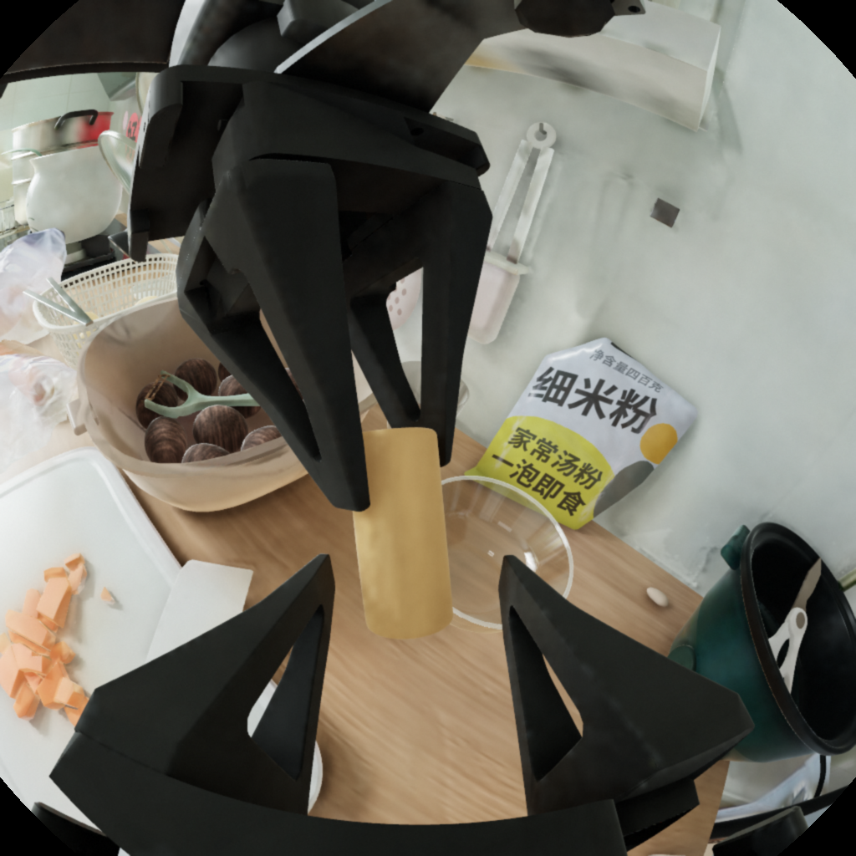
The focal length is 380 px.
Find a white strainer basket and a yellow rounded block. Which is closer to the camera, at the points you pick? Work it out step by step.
White strainer basket: at (47, 319), depth: about 26.4 cm
Yellow rounded block: at (403, 532), depth: about 9.0 cm
Depths: 9.0 < 26.4
Answer: yellow rounded block
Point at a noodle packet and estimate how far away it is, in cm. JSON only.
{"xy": [563, 456], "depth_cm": 32.6}
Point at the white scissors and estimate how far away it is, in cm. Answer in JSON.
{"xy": [797, 627], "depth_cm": 17.9}
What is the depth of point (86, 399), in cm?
18.4
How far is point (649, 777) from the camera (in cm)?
2.6
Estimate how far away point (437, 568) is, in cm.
9.3
